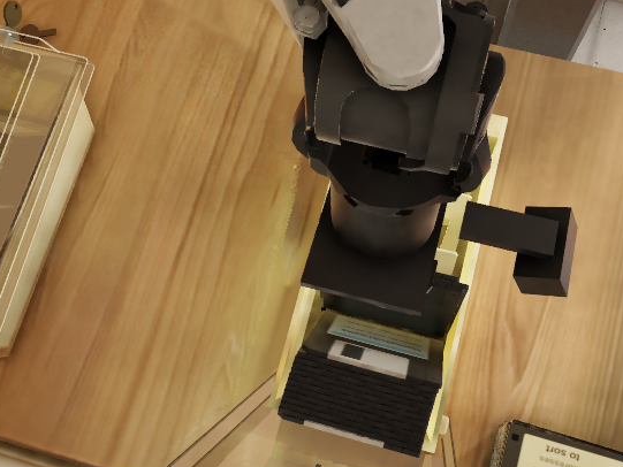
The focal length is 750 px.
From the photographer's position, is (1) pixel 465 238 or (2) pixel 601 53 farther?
(2) pixel 601 53

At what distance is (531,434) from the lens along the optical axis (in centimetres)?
49.9

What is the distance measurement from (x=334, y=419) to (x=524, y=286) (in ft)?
0.49

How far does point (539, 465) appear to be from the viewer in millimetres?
493

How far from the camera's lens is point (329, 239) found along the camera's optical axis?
1.320ft

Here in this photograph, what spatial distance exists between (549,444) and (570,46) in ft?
2.76

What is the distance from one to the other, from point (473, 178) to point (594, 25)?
1.08 metres

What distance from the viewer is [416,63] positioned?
9.95 inches

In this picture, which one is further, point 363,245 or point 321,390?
point 321,390

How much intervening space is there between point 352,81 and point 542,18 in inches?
37.61

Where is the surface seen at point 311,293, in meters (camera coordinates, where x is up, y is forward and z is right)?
(-0.045, 0.560, 0.000)

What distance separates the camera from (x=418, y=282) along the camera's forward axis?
39.0 cm

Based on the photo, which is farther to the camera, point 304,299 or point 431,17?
point 304,299

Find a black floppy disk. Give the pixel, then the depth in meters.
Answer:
[343,395], 0.469 meters

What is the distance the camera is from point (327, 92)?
0.28m

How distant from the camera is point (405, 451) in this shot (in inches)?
18.02

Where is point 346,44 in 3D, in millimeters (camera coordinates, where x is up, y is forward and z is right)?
(69, 272, 13)

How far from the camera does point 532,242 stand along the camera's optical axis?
382mm
